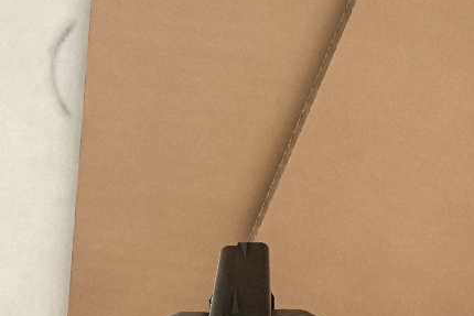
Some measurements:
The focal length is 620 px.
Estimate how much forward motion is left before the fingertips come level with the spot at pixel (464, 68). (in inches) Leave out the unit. 3.2
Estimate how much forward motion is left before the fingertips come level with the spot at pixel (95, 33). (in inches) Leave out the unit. 3.5
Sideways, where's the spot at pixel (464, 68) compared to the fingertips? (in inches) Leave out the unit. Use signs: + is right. 2.8
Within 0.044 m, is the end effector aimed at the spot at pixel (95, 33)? no
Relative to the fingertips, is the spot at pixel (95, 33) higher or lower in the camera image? higher
